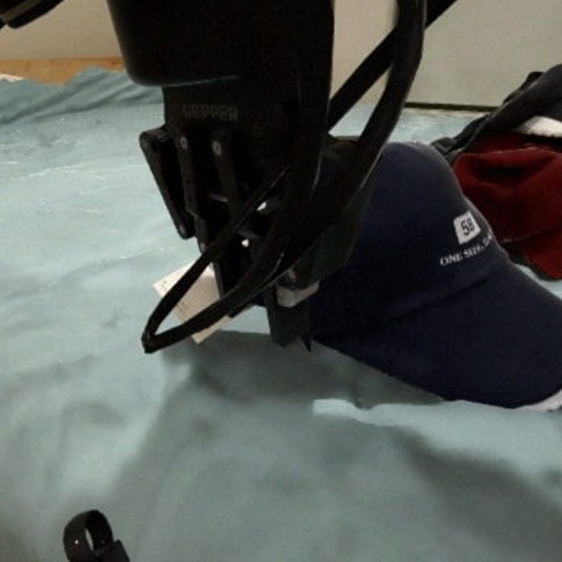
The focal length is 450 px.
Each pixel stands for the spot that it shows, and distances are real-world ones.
From the point at column 175, row 352 to the point at column 353, row 118 it is 125.4 centimetres.
Straight-line distance, the point at column 335, row 152 to the point at column 219, row 371: 15.9 centimetres.
The point at column 15, row 321 has a depth from the camera of 31.8 centimetres.
Along the optical axis, the point at column 353, row 118 is offset behind the point at column 367, row 536 by 120.3 centimetres.
The photo places the point at column 335, row 152 at a depth of 15.1 centimetres.
Measured in 3D, the distance from the point at column 483, row 359 to the point at column 15, row 321 is 31.5 centimetres.
